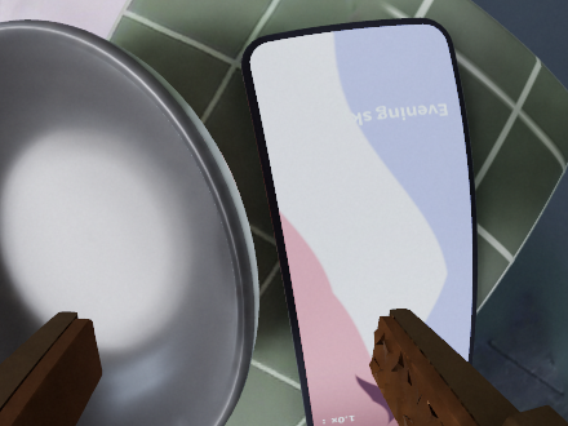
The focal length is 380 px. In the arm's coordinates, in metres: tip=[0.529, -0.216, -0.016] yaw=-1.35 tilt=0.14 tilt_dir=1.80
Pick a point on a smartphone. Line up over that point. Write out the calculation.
Smartphone: pixel (403, 222)
Spot straight below the gripper: (236, 336)
Gap right in the picture ≈ 0.047 m
Gap up in the picture ≈ 0.011 m
Picture right, in the arm's axes = (cos(yaw), sin(yaw)) = (cos(-1.35), sin(-1.35)) = (0.219, -0.976)
Picture up, in the arm's axes = (-sin(yaw), cos(yaw)) = (0.976, 0.219)
Move = gap right · picture right + gap up · picture up = 0.047 · (0.219, -0.976) + 0.011 · (0.976, 0.219) = (0.021, -0.043) m
Goal = tip + move = (0.529, -0.216) + (0.021, -0.043) = (0.550, -0.259) m
Length of the move = √(0.021² + (-0.043)²) = 0.048 m
Lined up before the move (within 0.02 m)? 0.048 ≥ 0.02, so no
